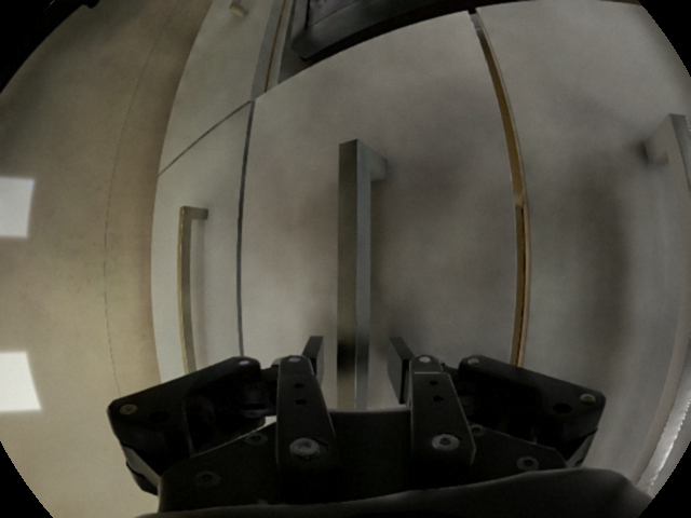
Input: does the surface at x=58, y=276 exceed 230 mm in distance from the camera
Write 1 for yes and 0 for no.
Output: 1
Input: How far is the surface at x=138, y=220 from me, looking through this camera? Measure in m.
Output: Approx. 0.477 m
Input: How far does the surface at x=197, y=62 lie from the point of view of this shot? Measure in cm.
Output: Approx. 38.5 cm
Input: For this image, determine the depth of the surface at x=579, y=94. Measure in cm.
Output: Approx. 8.2 cm
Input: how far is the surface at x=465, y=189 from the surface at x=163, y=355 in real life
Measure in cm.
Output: Approx. 52.8 cm
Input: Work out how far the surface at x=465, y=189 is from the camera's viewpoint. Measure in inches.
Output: Approx. 4.9 in
